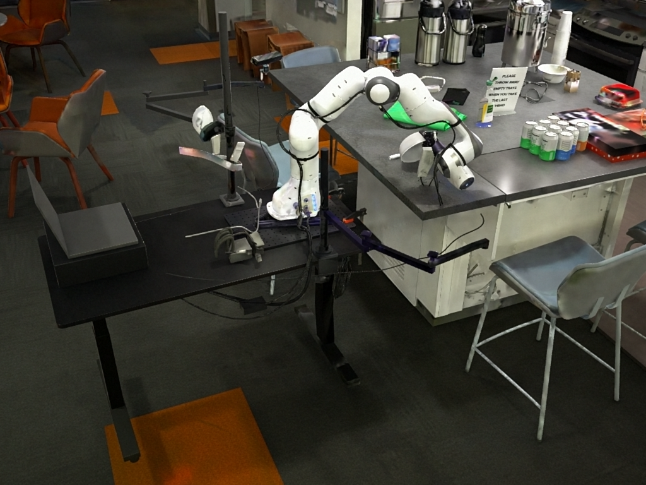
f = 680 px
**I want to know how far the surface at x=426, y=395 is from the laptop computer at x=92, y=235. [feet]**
The vector from the surface at x=426, y=395 to the laptop computer at x=92, y=235 has a length of 5.4 ft.

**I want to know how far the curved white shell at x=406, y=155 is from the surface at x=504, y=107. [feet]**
The vector from the curved white shell at x=406, y=155 to the surface at x=504, y=107 has a length of 2.7 ft.

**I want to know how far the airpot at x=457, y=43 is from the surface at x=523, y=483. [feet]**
The vector from the airpot at x=457, y=43 to the surface at x=523, y=483 has a length of 8.3 ft.

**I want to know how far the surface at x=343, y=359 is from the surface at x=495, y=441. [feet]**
The vector from the surface at x=343, y=359 to the surface at x=495, y=441 has a length of 2.4 ft.

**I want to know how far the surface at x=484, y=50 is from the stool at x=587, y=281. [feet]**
The vector from the surface at x=484, y=50 to the stool at x=587, y=281 has a length of 7.3 ft.

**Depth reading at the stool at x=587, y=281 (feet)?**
The depth at the stool at x=587, y=281 is 8.1 ft.

